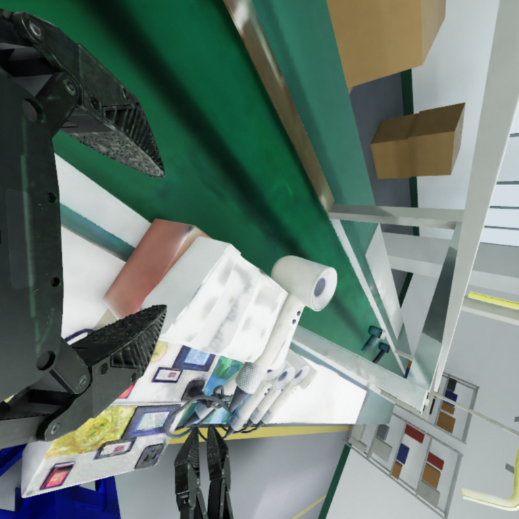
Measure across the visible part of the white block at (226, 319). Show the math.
True size ≈ 18.6 cm
Edge pixels: (169, 270), (263, 350)
Apparent size = sqrt((263 - 169)^2 + (350 - 270)^2) = 123 px
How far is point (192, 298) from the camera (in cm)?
25.4
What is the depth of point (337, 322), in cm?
114.5
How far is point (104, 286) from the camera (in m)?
0.38
